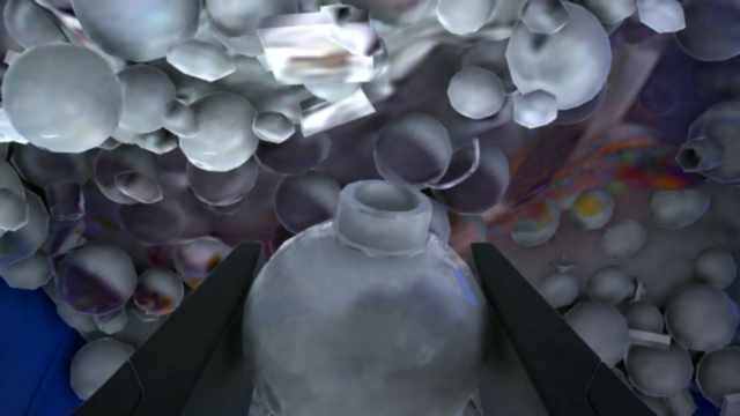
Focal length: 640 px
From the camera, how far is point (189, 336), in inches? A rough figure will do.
Approximately 4 in
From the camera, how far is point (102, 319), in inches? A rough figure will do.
Approximately 12 in
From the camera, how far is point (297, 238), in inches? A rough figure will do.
Approximately 4 in
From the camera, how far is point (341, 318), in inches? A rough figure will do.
Approximately 3 in
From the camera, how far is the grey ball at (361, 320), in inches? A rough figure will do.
Approximately 3 in
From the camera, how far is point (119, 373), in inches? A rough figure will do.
Approximately 3 in
